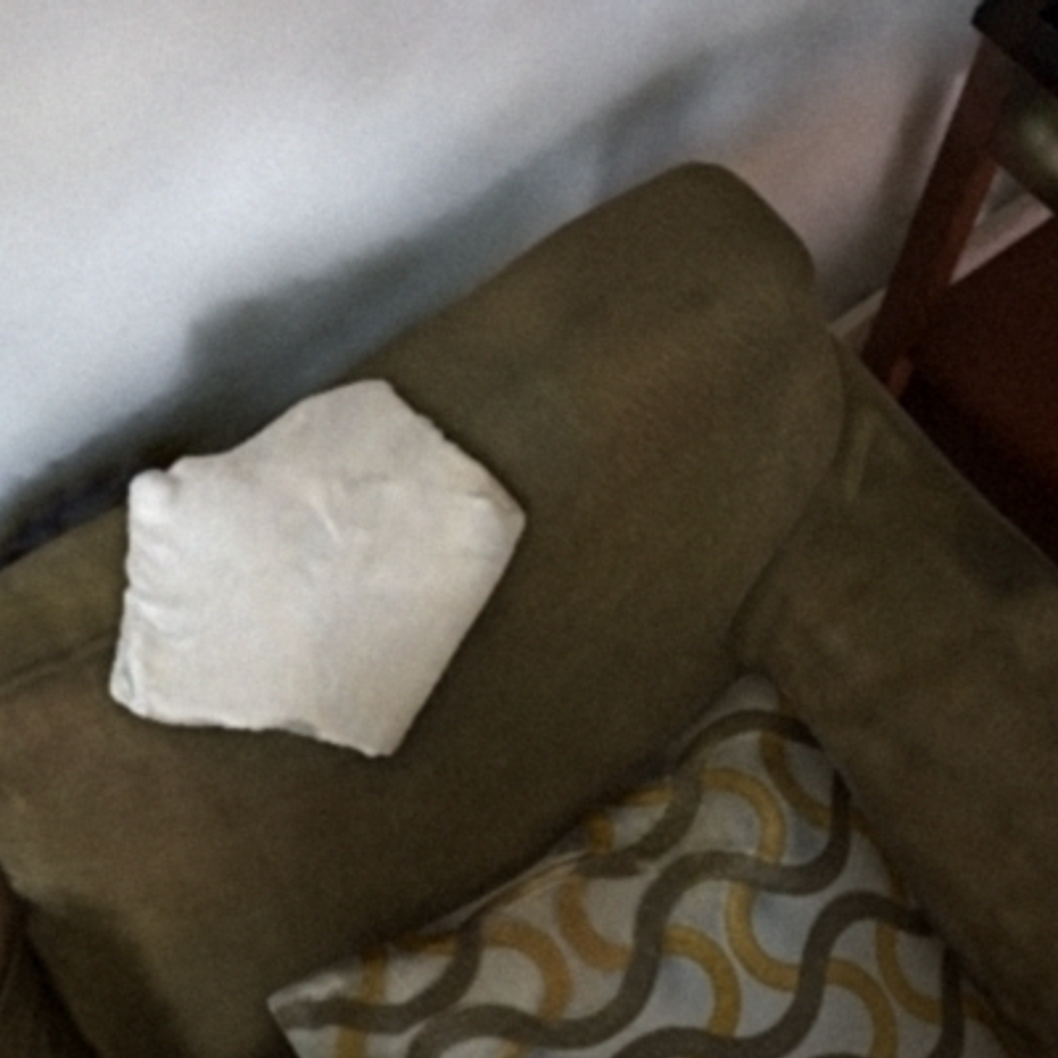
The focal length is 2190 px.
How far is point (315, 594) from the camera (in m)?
1.398
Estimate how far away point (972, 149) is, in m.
2.008
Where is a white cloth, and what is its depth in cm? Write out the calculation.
Position in the image: (312, 550)
Opposite edges: (129, 527), (493, 587)
Apparent size = sqrt((493 - 129)^2 + (587 - 527)^2) = 369 px
Physical size: about 24.0 cm
Distance from the camera = focal length * physical size / apparent size = 2190 * 24.0 / 369 = 142.4 cm
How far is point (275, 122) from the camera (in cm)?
139.9
